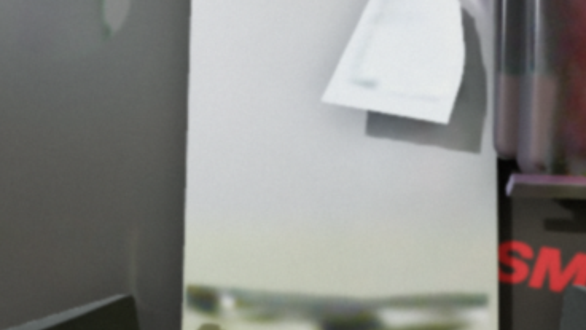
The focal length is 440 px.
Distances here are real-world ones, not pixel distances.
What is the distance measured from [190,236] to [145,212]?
0.015m

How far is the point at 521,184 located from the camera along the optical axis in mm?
85

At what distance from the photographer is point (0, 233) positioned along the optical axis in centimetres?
12.5

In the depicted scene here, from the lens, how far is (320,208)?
4.12 inches

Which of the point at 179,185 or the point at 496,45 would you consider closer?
the point at 496,45

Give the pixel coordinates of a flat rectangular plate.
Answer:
(357, 238)

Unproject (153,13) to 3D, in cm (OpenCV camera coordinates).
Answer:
(-3.5, -3.9, 12.1)

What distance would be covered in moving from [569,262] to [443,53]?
0.192ft

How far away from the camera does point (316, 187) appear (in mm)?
105

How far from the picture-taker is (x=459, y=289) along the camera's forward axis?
3.83 inches

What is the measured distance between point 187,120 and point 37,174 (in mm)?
41

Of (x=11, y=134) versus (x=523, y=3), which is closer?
(x=523, y=3)

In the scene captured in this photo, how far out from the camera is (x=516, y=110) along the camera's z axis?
9.4 centimetres

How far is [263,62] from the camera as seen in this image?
10.9 cm

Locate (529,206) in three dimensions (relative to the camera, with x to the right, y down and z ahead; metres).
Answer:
(0.058, 0.010, 0.099)

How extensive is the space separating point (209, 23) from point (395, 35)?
0.047 m

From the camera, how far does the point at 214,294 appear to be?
109mm
